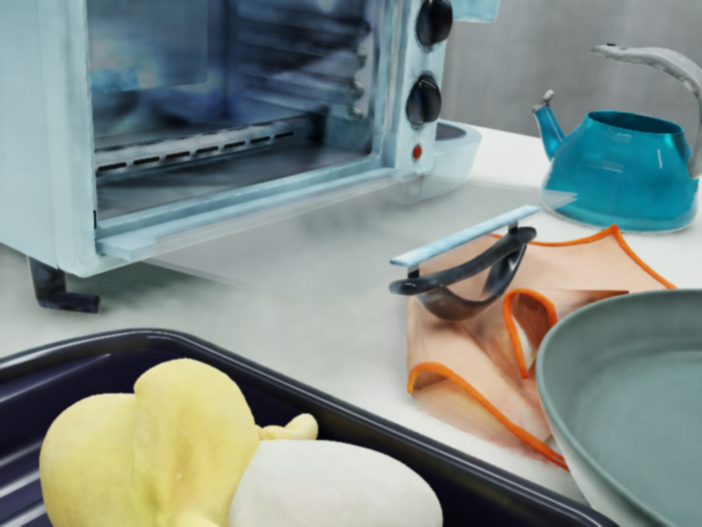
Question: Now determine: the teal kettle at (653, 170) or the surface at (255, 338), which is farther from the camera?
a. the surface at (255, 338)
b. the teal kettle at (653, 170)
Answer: b

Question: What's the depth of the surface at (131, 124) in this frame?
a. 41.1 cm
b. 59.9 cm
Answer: b

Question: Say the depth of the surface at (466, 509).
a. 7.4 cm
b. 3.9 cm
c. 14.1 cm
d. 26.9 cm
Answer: d

